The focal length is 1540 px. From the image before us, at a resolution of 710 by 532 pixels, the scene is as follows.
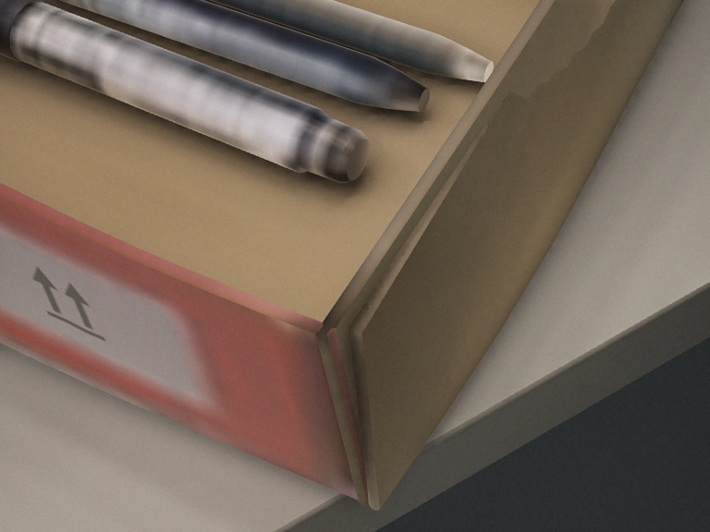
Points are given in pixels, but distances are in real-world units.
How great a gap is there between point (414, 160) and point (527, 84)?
2.72 inches

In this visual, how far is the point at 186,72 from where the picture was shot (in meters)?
0.411

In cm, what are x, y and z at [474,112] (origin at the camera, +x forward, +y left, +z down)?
(32.5, -2.5, -3.2)

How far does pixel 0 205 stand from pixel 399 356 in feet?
0.303

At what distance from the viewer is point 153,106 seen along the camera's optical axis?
41.6 cm

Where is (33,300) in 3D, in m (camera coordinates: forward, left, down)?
(0.362, 0.076, 0.008)

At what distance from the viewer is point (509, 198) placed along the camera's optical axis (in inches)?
13.99

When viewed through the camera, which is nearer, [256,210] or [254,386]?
[254,386]

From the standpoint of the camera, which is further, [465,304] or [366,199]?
[366,199]

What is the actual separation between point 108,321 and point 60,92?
11.2cm

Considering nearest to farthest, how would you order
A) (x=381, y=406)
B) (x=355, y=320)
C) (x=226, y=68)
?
1. (x=355, y=320)
2. (x=381, y=406)
3. (x=226, y=68)

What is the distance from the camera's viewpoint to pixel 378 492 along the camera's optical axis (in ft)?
1.145

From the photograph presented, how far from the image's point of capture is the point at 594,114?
391 mm

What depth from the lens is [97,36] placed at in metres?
0.423

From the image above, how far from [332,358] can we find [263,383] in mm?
31

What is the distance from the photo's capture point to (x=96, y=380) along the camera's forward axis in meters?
0.379

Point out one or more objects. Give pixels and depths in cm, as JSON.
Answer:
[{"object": "white marker", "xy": [287, 131], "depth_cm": 39.7}, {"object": "dark blue pen", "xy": [364, 85], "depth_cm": 41.0}, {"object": "grey pen", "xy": [409, 40], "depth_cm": 41.8}]

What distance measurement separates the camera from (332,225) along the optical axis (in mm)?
398
